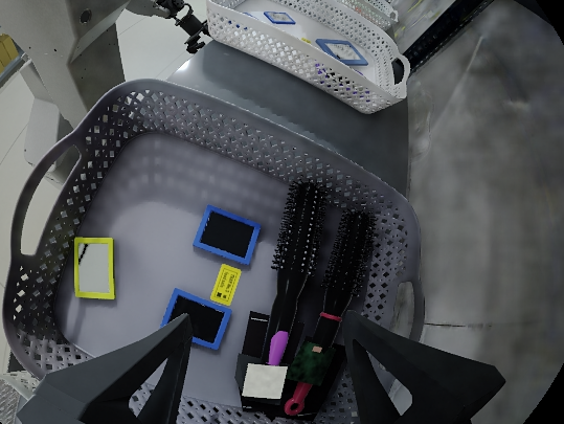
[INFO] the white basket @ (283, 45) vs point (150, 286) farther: the white basket @ (283, 45)
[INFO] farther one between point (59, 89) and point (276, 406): point (59, 89)
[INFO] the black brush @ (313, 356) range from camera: 18.4 cm
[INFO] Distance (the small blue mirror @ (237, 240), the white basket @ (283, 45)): 25.3 cm
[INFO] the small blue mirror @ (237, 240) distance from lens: 21.1 cm
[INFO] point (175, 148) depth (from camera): 21.4 cm
